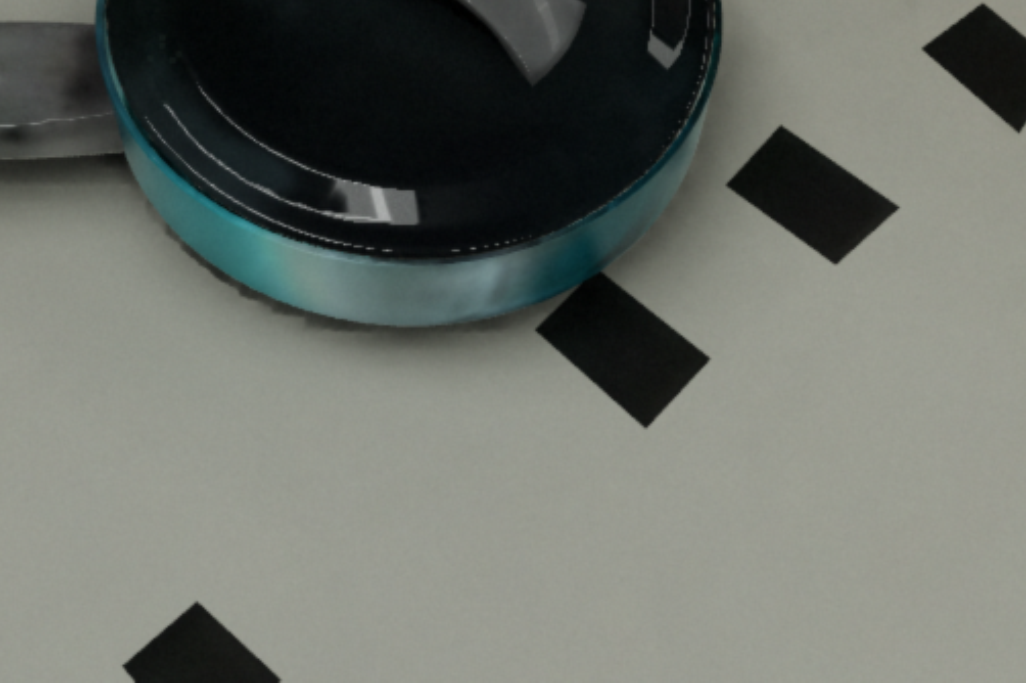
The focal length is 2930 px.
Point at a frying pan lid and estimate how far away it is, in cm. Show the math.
Position in the image: (260, 35)
Opposite edges: (106, 16), (715, 16)
Span in the image = 715 - 106 = 609 px
Physical span ≈ 11.0 cm
Distance = focal length · physical span / span in the image = 2930 · 11.0 / 609 = 52.9 cm
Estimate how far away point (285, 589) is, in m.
0.495
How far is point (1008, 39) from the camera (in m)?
0.573
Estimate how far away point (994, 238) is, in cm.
54.4
